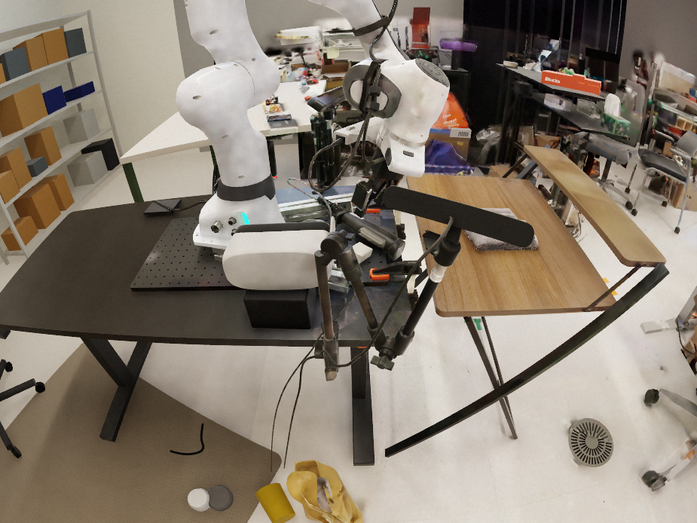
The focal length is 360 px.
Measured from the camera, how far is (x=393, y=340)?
0.530 metres

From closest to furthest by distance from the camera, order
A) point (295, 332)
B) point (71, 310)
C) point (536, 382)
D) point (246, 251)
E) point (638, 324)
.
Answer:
point (246, 251) → point (295, 332) → point (71, 310) → point (536, 382) → point (638, 324)

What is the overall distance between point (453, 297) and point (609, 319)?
37.6cm

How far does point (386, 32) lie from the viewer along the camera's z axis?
23.16 inches

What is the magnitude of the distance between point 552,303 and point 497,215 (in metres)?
0.453

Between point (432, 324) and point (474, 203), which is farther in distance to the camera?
point (432, 324)

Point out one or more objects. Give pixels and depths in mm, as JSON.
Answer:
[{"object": "yellow bag", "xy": [301, 484], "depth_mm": 827}, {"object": "headset", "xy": [266, 264], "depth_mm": 581}]

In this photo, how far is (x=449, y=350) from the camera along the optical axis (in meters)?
1.461

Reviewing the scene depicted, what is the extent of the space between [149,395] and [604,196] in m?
1.769

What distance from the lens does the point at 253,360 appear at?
1.443 m

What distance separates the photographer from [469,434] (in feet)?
3.770

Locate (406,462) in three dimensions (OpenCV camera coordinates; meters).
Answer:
(0.201, 0.681, 1.085)

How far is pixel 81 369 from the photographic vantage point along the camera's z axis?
4.430 feet

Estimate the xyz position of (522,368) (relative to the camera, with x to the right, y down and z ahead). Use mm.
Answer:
(738, 446, 1357)

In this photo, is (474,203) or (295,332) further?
(474,203)

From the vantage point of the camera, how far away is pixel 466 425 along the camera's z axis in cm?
118.0

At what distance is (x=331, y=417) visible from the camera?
1234 millimetres

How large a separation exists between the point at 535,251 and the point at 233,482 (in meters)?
1.172
